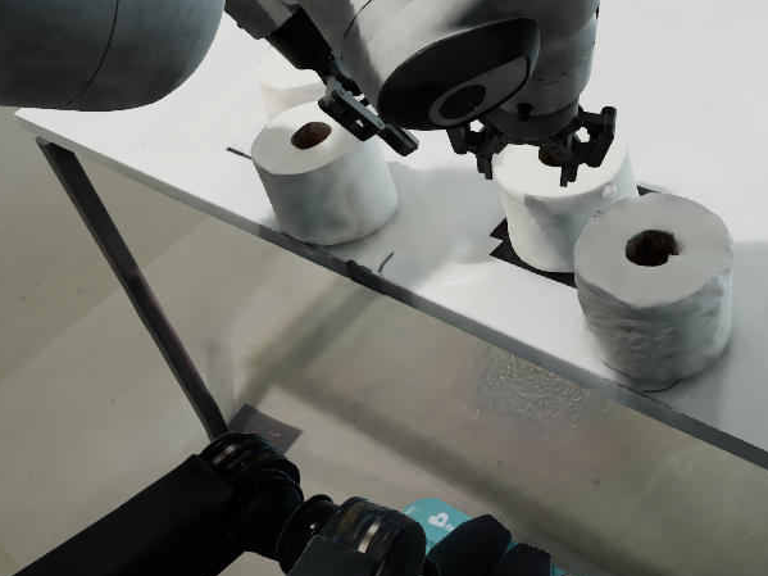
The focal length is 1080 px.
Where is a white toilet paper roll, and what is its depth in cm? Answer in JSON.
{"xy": [307, 150], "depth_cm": 109.5}
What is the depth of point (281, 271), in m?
2.26
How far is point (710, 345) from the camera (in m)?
0.91
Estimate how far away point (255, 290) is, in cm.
223.5
